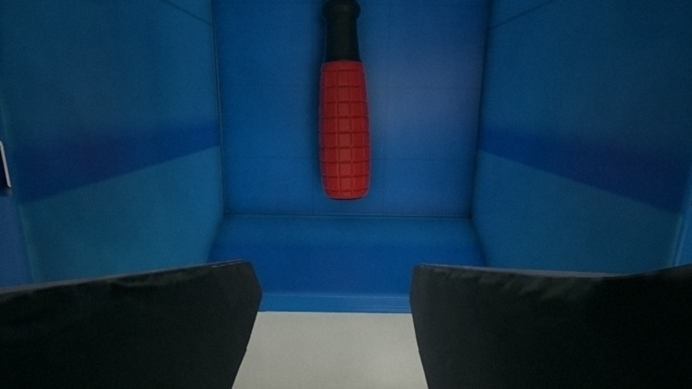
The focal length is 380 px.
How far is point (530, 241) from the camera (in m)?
0.13
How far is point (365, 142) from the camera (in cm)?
16.2
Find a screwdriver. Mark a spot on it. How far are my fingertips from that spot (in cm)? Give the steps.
Where the fingertips would meet: at (335, 255), depth ≈ 8.9 cm
Screwdriver: at (350, 124), depth ≈ 15.7 cm
Ahead = object depth - fingertip depth = 15.7 - 8.9 = 6.8 cm
Right of the fingertips ≈ 0.4 cm
Down from the fingertips ≈ -4.3 cm
Total distance = √(ahead² + right² + down²) = √(6.8² + 0.4² + (-4.3)²) = 8.1 cm
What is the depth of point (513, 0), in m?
0.15
